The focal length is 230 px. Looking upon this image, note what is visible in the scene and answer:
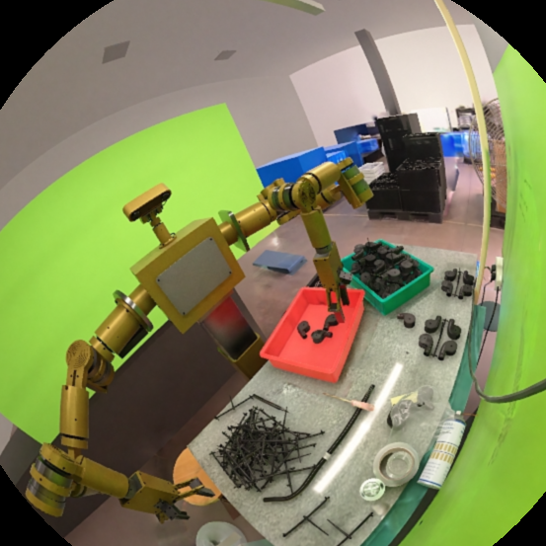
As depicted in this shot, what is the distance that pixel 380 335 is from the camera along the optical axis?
2.214 feet

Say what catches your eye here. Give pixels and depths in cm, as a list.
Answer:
- dark cable (504, 399): 11.5 cm
- clear bag (424, 409): 38.9 cm
- spray can (441, 460): 27.1 cm
- clear tape roll (413, 470): 28.4 cm
- green tray (387, 302): 69.9 cm

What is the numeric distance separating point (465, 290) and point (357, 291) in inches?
16.23

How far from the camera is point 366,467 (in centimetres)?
36.8

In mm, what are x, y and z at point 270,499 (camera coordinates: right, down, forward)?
(-15, 550, 365)

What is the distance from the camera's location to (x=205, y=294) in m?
0.733

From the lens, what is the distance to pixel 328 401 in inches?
22.30

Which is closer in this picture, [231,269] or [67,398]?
[67,398]

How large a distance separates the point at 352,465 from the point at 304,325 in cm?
51.1

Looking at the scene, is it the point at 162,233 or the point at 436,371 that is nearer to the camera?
the point at 436,371

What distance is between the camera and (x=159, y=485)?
25.8 cm

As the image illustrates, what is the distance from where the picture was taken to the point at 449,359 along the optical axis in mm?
486

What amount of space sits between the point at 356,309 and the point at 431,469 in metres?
0.526

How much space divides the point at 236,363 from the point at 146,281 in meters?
0.489

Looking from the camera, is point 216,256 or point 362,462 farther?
point 216,256

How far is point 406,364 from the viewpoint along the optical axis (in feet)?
1.799

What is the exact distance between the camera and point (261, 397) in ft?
2.149

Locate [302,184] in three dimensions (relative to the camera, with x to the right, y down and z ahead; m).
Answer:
(0.063, -0.194, 0.472)
